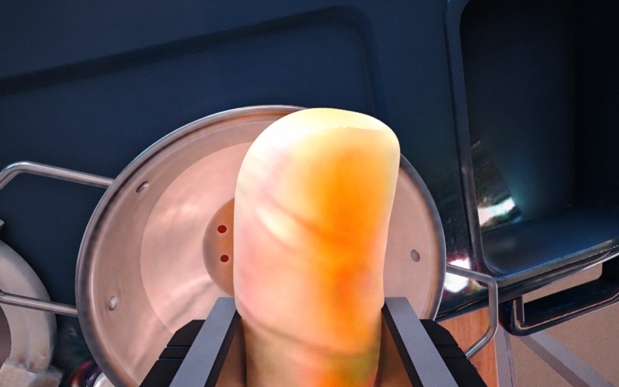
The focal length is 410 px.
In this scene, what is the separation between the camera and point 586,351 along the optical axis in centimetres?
129.3

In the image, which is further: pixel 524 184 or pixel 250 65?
pixel 524 184

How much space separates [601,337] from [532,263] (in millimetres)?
1458

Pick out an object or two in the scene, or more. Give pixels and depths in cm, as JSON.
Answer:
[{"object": "bread", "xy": [311, 329], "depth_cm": 7.4}]

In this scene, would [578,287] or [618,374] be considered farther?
[618,374]

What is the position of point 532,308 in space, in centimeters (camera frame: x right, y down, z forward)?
(10.2, 5.3, 18.8)

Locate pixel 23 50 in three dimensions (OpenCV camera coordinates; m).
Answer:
(-0.076, -0.038, 0.109)

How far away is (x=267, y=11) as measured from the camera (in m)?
0.120

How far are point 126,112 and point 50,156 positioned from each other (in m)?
0.026

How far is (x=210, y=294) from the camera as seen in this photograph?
0.136 metres

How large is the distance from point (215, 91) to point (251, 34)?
2.0 centimetres

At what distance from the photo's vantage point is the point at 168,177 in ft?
0.366

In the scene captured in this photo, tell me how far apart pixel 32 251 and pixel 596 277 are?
1455 millimetres

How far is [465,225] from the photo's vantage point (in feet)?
0.507

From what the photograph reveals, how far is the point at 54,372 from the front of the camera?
135mm

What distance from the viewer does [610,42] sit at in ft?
0.531

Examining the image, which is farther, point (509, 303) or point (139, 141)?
point (509, 303)

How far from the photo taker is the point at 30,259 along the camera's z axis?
129 mm
